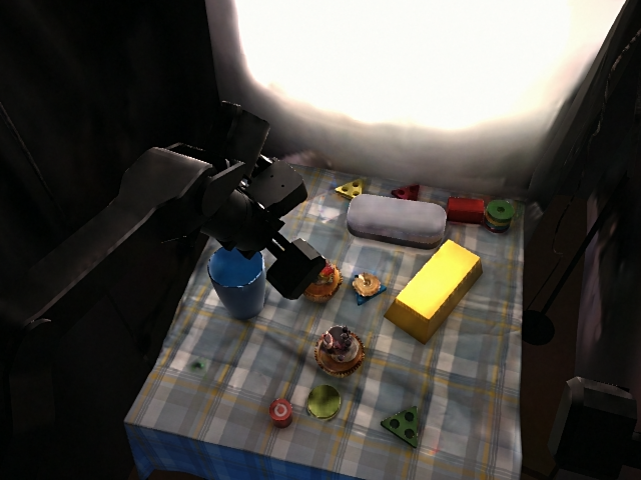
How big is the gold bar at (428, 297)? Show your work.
Physical size ≈ 15.8 cm
Endpoints: (403, 329), (467, 250)
Apparent size = √((467 - 403)² + (329 - 250)²) = 102 px
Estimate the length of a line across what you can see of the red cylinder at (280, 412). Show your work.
Physical size ≈ 3.8 cm
Endpoints: (278, 399), (284, 427)
Apparent size = √((284 - 278)² + (427 - 399)²) = 29 px
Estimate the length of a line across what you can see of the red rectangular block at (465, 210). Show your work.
Physical size ≈ 6.1 cm
Endpoints: (445, 208), (483, 212)
Apparent size = √((483 - 445)² + (212 - 208)²) = 38 px
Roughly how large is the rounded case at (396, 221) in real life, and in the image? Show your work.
Physical size ≈ 15.7 cm
Endpoints: (347, 215), (444, 228)
Apparent size = √((444 - 347)² + (228 - 215)²) = 98 px
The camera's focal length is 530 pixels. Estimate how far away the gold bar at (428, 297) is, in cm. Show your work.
Distance from the camera = focal length · physical size / apparent size = 530 · 15.8 / 102 = 82.1 cm
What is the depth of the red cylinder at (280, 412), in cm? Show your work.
Distance from the camera = focal length · physical size / apparent size = 530 · 3.8 / 29 = 69.4 cm
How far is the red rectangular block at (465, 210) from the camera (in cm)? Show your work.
Distance from the camera = focal length · physical size / apparent size = 530 · 6.1 / 38 = 85.1 cm
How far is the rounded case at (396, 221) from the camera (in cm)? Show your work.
Distance from the camera = focal length · physical size / apparent size = 530 · 15.7 / 98 = 84.9 cm
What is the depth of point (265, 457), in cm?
66.4
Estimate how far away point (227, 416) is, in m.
0.69
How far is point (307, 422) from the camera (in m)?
0.69
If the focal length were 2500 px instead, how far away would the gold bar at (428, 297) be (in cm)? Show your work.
Distance from the camera = focal length · physical size / apparent size = 2500 · 15.8 / 102 = 387.3 cm
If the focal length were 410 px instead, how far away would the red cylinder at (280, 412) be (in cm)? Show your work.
Distance from the camera = focal length · physical size / apparent size = 410 · 3.8 / 29 = 53.7 cm
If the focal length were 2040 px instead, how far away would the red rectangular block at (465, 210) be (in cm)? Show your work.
Distance from the camera = focal length · physical size / apparent size = 2040 · 6.1 / 38 = 327.5 cm
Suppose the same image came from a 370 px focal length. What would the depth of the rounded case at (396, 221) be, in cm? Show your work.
Distance from the camera = focal length · physical size / apparent size = 370 · 15.7 / 98 = 59.3 cm
